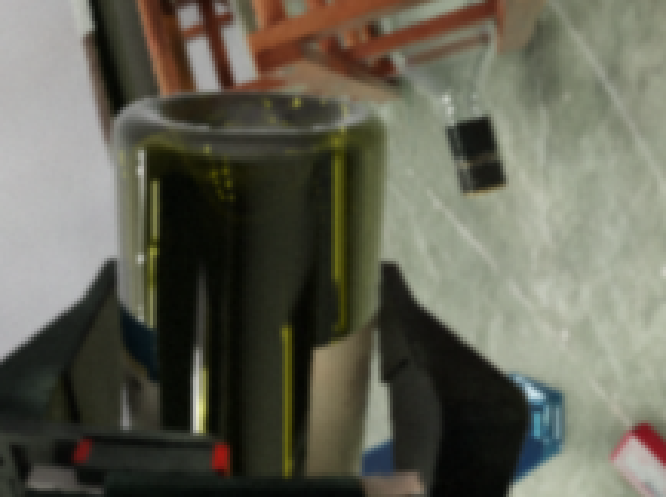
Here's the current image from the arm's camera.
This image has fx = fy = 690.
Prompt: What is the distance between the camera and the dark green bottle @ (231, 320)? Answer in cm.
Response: 16.0 cm

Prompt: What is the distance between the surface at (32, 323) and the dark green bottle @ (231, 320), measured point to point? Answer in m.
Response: 0.869 m

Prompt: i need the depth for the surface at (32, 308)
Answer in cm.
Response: 89.9 cm

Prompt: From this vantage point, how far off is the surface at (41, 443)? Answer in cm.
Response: 13.1 cm

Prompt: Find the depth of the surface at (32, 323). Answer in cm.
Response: 92.3 cm

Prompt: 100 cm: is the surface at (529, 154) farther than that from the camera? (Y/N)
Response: N

